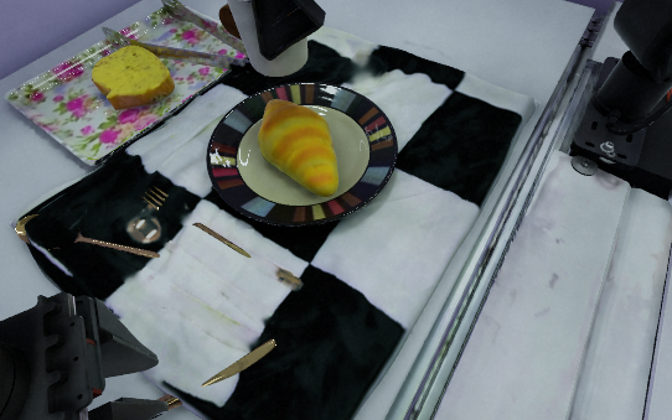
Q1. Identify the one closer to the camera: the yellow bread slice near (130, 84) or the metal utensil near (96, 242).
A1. metal utensil

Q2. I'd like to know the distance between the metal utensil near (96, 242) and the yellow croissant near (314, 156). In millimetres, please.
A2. 246

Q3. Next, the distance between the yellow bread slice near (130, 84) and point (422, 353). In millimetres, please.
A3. 494

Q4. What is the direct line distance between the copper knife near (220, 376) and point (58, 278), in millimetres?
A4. 201

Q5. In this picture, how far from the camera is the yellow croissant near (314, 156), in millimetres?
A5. 390

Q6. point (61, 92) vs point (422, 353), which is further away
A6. point (61, 92)

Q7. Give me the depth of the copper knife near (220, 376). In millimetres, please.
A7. 315

